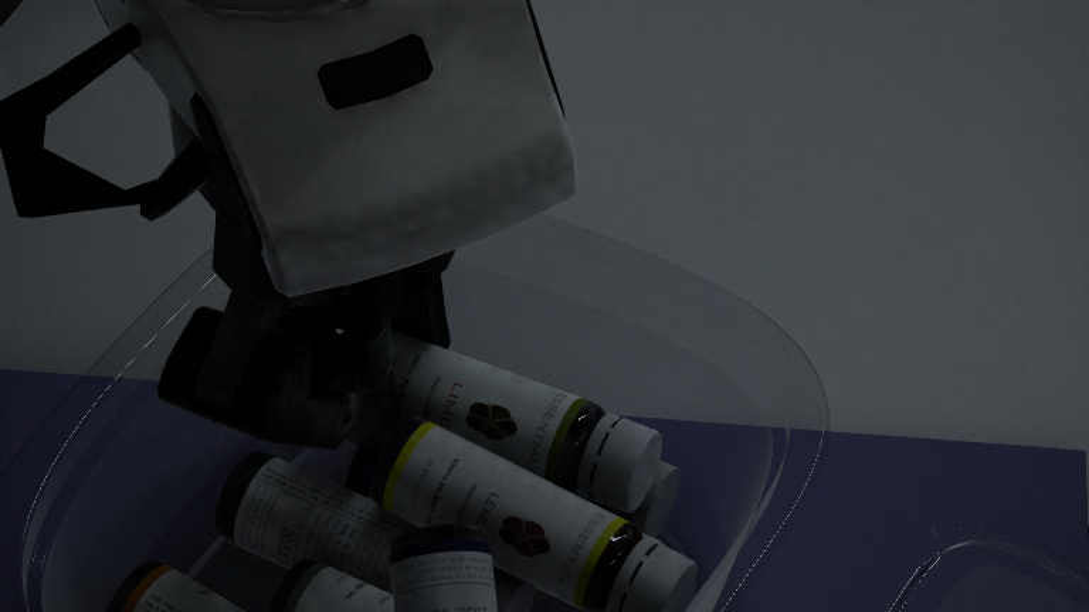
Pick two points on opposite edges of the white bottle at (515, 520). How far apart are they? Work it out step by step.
True span ≈ 6.4 cm
Edge pixels: (382, 453), (618, 572)
Span in the image = √((618 - 382)² + (572 - 453)²) = 264 px
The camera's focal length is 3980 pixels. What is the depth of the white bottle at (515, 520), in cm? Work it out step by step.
Distance = focal length · true span / span in the image = 3980 · 6.4 / 264 = 96.5 cm
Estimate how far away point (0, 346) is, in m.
1.027
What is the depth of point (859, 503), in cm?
99.8
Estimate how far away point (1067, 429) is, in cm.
102.4
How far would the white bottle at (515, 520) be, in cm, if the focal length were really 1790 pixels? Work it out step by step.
Distance = focal length · true span / span in the image = 1790 · 6.4 / 264 = 43.4 cm
